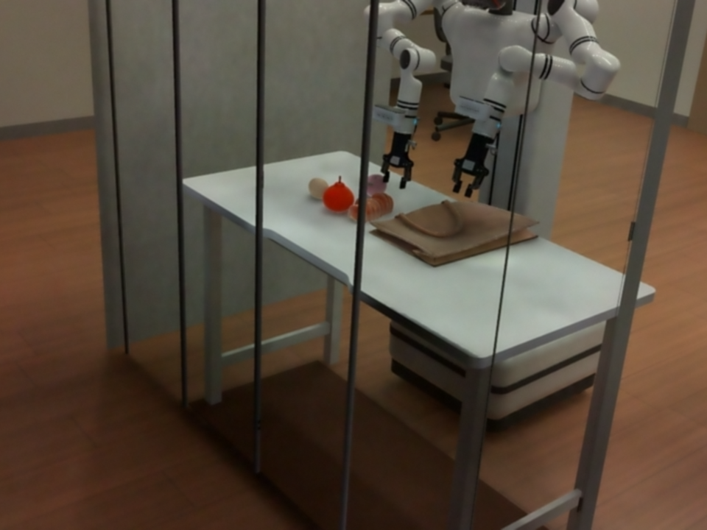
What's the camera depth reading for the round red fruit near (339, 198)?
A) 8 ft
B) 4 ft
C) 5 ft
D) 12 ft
A
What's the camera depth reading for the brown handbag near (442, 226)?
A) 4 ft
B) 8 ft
B
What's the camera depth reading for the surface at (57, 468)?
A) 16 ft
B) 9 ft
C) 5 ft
B
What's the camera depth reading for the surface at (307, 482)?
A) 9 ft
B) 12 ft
A
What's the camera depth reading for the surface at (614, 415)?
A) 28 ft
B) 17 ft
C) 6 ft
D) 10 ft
D
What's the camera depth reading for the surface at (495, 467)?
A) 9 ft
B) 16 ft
A
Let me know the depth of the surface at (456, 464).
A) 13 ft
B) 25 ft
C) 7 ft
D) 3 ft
C
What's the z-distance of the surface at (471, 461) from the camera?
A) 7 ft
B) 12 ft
A
